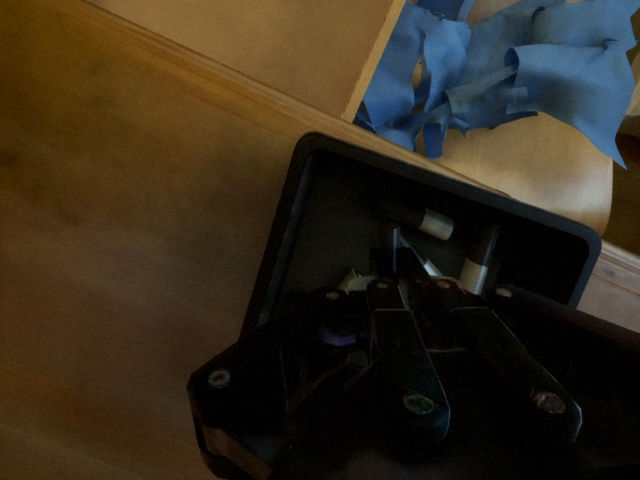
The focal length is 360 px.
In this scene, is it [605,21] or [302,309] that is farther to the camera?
[605,21]

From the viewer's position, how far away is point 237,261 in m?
0.243

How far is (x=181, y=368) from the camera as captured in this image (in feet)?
0.833

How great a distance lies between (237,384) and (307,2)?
15.96 inches

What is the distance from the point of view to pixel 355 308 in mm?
123

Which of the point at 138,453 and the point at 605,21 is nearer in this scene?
the point at 138,453

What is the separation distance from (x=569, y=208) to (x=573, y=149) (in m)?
0.093

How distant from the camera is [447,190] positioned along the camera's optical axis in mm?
188

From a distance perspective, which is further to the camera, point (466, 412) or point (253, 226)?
point (253, 226)

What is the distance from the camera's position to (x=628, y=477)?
0.119 ft

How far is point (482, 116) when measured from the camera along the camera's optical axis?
1.588ft

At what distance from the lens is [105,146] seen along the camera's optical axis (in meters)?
0.231

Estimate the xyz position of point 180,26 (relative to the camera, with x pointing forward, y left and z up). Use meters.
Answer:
(0.374, 0.146, 0.223)

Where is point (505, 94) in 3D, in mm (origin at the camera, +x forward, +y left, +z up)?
(434, -226, 177)

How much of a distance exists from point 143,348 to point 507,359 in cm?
24.3

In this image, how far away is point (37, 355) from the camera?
0.826ft
